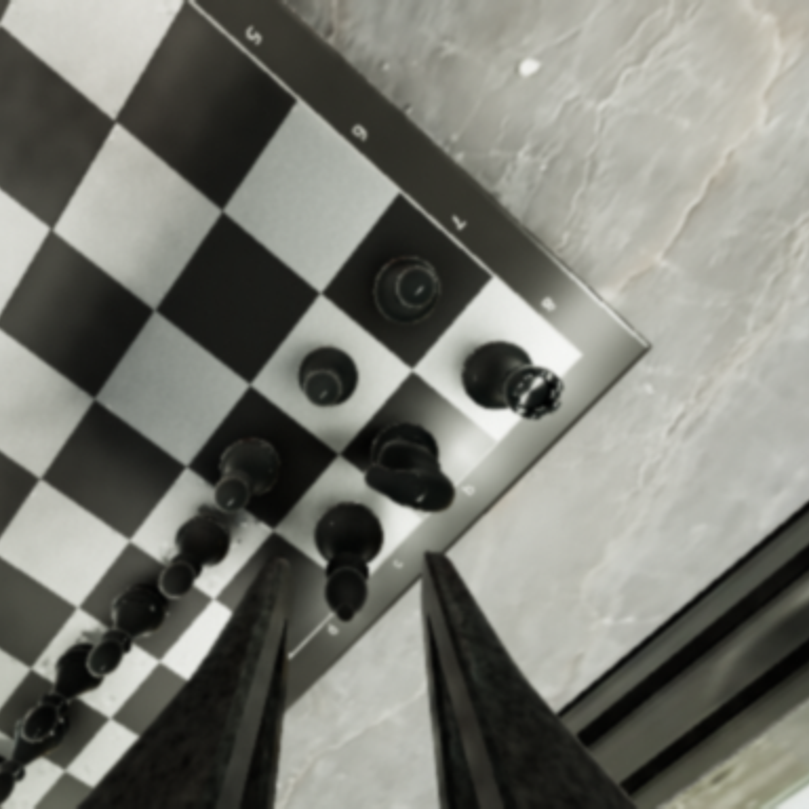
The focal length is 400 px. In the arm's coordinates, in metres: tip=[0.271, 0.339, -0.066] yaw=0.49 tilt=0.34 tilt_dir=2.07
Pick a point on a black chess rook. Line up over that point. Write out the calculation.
Black chess rook: pixel (519, 386)
Where the gripper would land: (357, 524)
Offset right in the image ~ 0.033 m
Offset up in the image ~ 0.047 m
Image right, in the arm's axes = (cos(yaw), sin(yaw)) = (cos(0.49), sin(0.49)) = (0.882, 0.471)
Image up, in the arm's axes = (-sin(yaw), cos(yaw)) = (-0.471, 0.882)
Move = offset right * image right + offset up * image up = 0.033 * (0.882, 0.471) + 0.047 * (-0.471, 0.882) = (0.007, 0.057) m
Goal = tip + move = (0.271, 0.339) + (0.007, 0.057) = (0.278, 0.396) m
Length of the move = sqrt(0.007**2 + 0.057**2) = 0.057 m
Lined up already (within 0.02 m)? 0.057 >= 0.02, so no
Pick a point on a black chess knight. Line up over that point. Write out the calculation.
Black chess knight: pixel (409, 445)
Where the gripper would land: (357, 524)
Offset right in the image ~ 0.014 m
Offset up in the image ~ 0.029 m
Image right, in the arm's axes = (cos(yaw), sin(yaw)) = (cos(0.49), sin(0.49)) = (0.882, 0.471)
Image up, in the arm's axes = (-sin(yaw), cos(yaw)) = (-0.471, 0.882)
Move = offset right * image right + offset up * image up = 0.014 * (0.882, 0.471) + 0.029 * (-0.471, 0.882) = (-0.001, 0.032) m
Goal = tip + move = (0.271, 0.339) + (-0.001, 0.032) = (0.270, 0.371) m
Length of the move = sqrt((-0.001)**2 + 0.032**2) = 0.032 m
Lined up already (within 0.02 m)? 0.032 >= 0.02, so no
